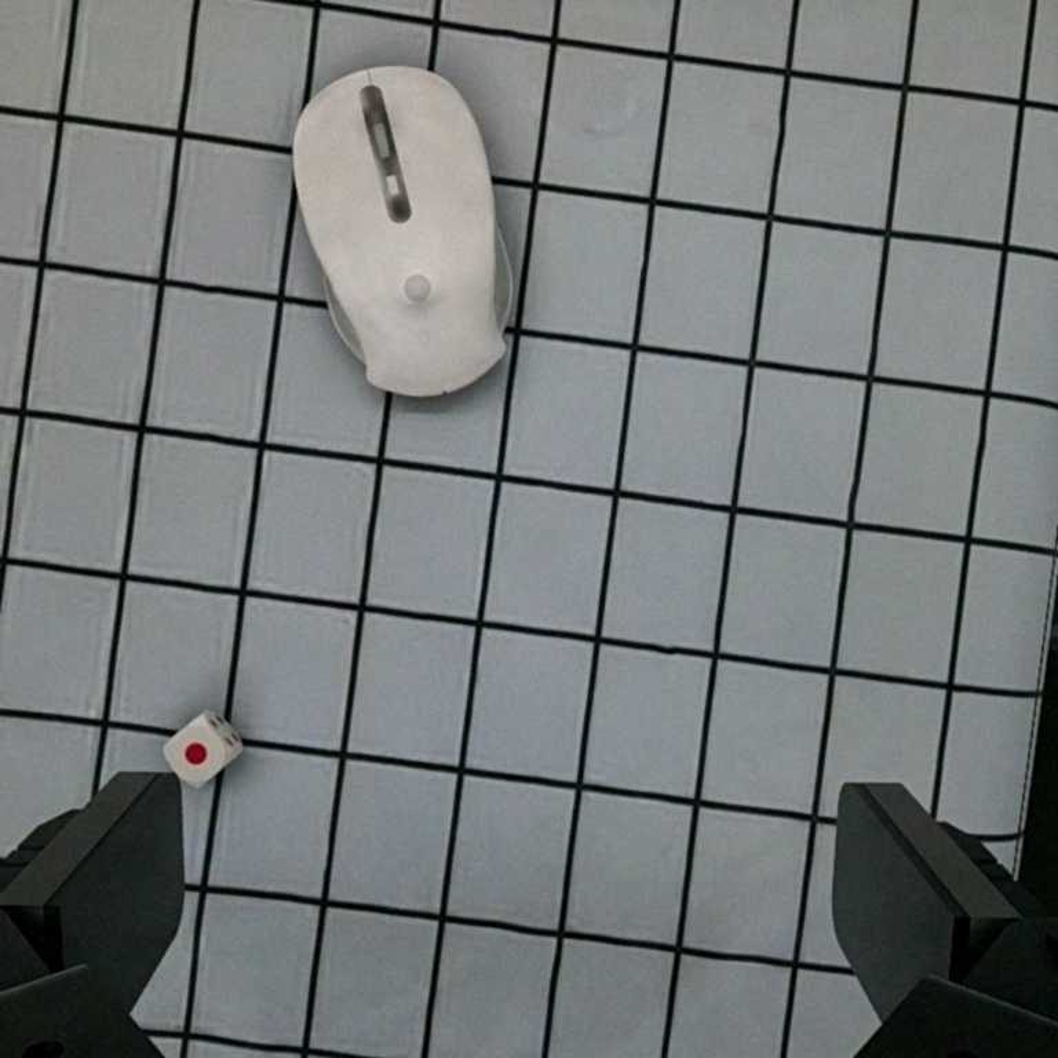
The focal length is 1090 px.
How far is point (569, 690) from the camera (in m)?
0.348
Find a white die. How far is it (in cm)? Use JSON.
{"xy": [188, 745], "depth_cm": 32.8}
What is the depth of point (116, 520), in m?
0.345
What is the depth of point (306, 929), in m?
0.346
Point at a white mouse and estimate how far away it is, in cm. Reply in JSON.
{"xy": [385, 134], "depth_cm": 31.7}
